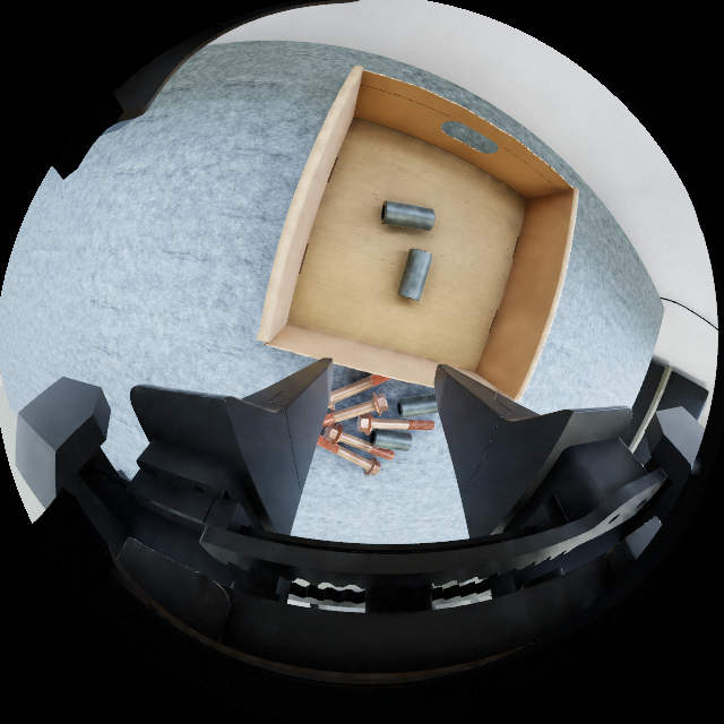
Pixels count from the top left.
- How far does the copper bolt at (376, 405) lie from the point of view of this shot (m)? Digits only.
= 0.198
- How distant is the dark grey sleeve at (413, 411) from the copper bolt at (376, 405) (m)? Digits only.
= 0.034
- What's the range from the camera to the dark grey sleeve at (413, 411) (m)? Digits only.
= 0.207
- Report the depth value at the spot at (267, 263). In m, please. Digits only.
= 0.170
- Tell me the distance between the spot at (267, 263) and the spot at (445, 129). In m, please. Digits only.
= 0.190
- How far do you reckon the spot at (131, 304) is from the spot at (539, 384) (m)? Digits only.
= 0.429
